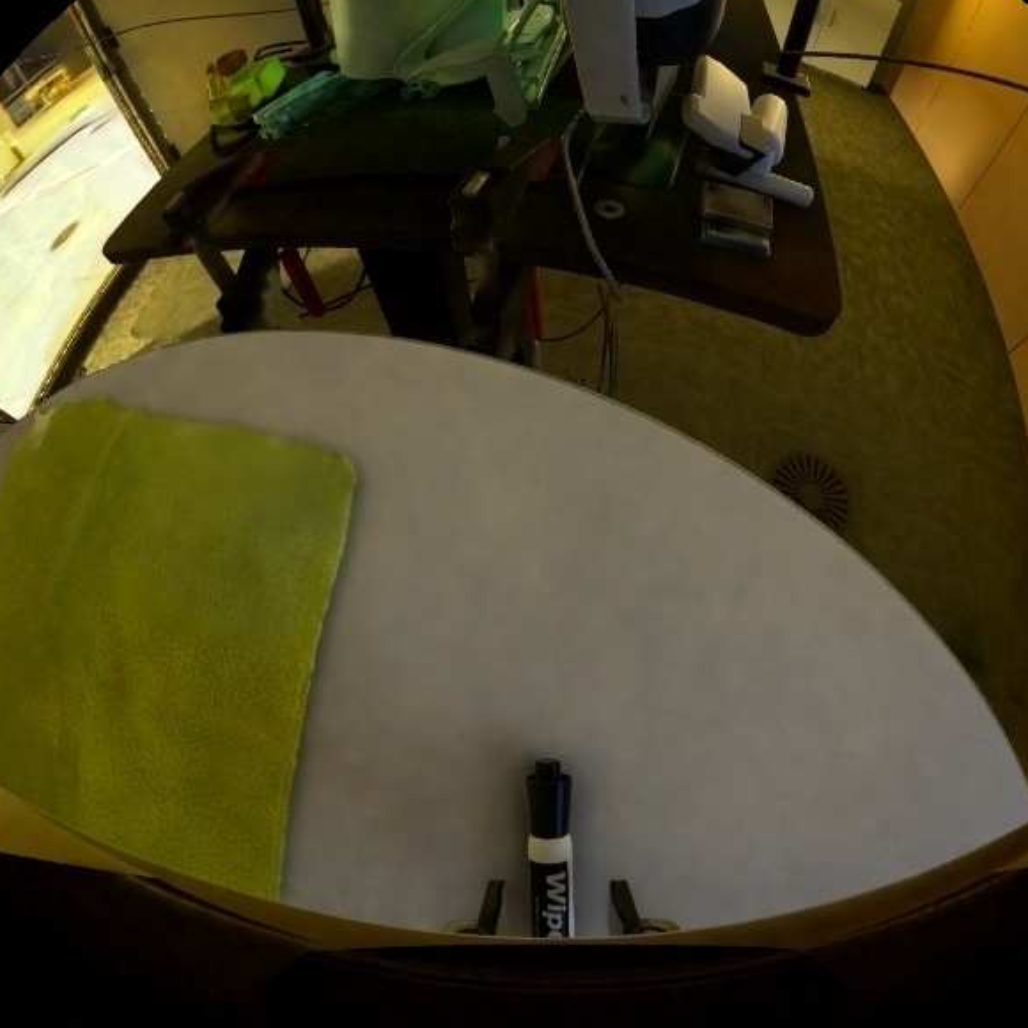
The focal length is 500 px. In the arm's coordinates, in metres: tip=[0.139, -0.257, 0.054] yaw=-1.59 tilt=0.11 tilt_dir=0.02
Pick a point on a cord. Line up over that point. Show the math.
Cord: at (610, 348)
Going straight down, the gripper lands at: (557, 894)
Gap right in the picture: about 0.041 m
Gap up in the picture: about 0.317 m
Picture right, in the arm's axes = (cos(yaw), sin(yaw)) = (cos(-1.59), sin(-1.59)) = (-0.019, -1.000)
Picture up, in the arm's axes = (-sin(yaw), cos(yaw)) = (1.000, -0.019)
Move = gap right * picture right + gap up * picture up = 0.041 * (-0.019, -1.000) + 0.317 * (1.000, -0.019) = (0.316, -0.047) m
Goal = tip + move = (0.139, -0.257) + (0.316, -0.047) = (0.455, -0.304) m
Length of the move = sqrt(0.316^2 + (-0.047)^2) = 0.319 m
Lined up before the move (within 0.02 m)? 0.319 >= 0.02, so no
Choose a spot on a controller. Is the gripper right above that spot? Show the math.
Controller: at (745, 160)
Going straight down, the gripper lands at: (557, 894)
Gap right in the picture: about 0.117 m
Gap up in the picture: about 0.374 m
Picture right, in the arm's axes = (cos(yaw), sin(yaw)) = (cos(-1.59), sin(-1.59)) = (-0.019, -1.000)
Picture up, in the arm's axes = (-sin(yaw), cos(yaw)) = (1.000, -0.019)
Move = gap right * picture right + gap up * picture up = 0.117 * (-0.019, -1.000) + 0.374 * (1.000, -0.019) = (0.372, -0.124) m
Goal = tip + move = (0.139, -0.257) + (0.372, -0.124) = (0.511, -0.381) m
Length of the move = sqrt(0.372^2 + (-0.124)^2) = 0.392 m
Lined up (within 0.02 m)? 0.392 >= 0.02, so no
